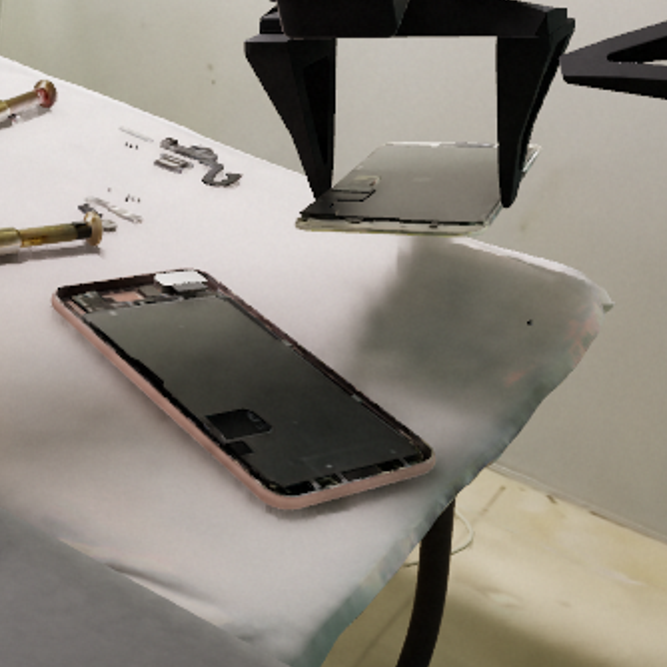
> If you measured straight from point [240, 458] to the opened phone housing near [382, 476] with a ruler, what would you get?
51 mm
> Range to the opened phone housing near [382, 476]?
539 mm
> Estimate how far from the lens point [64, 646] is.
354 mm
